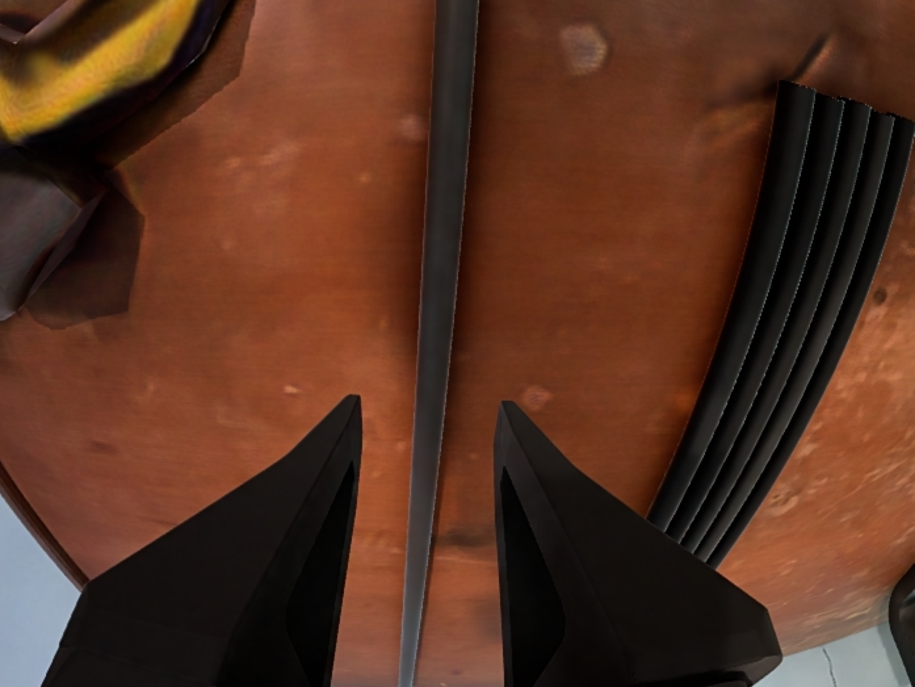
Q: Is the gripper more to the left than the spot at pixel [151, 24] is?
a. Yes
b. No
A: b.
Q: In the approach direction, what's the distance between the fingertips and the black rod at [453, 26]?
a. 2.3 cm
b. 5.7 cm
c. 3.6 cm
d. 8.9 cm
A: c.
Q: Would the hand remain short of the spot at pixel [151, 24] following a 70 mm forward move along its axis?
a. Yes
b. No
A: b.
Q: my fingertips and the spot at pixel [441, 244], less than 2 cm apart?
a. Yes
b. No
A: b.
